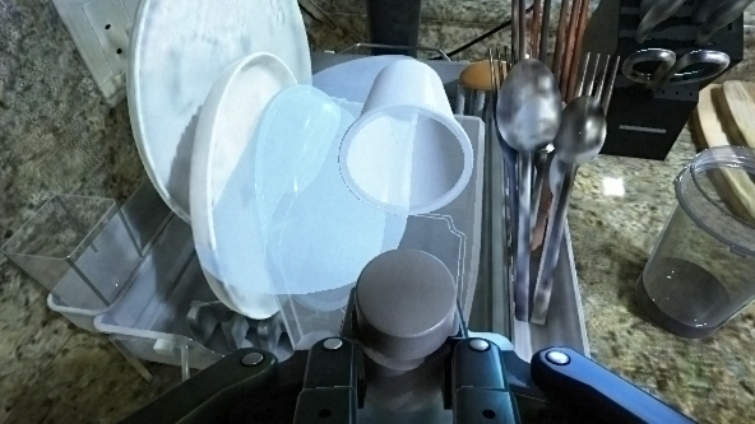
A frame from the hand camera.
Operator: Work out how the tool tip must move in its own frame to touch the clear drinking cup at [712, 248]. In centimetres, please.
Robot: right 23.0 cm, then down 3.2 cm, then forward 16.6 cm
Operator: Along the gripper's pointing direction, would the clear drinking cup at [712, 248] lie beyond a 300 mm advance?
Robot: nope
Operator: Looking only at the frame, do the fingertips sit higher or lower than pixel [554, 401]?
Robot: higher
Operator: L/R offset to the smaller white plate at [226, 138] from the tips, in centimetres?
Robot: left 11.5 cm
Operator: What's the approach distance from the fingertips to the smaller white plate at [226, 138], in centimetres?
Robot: 14.3 cm
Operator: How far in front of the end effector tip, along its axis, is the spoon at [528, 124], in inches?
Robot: 6.1 in
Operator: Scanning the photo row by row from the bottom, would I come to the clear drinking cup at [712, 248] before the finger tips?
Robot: nope
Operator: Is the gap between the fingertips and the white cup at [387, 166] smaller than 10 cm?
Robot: nope
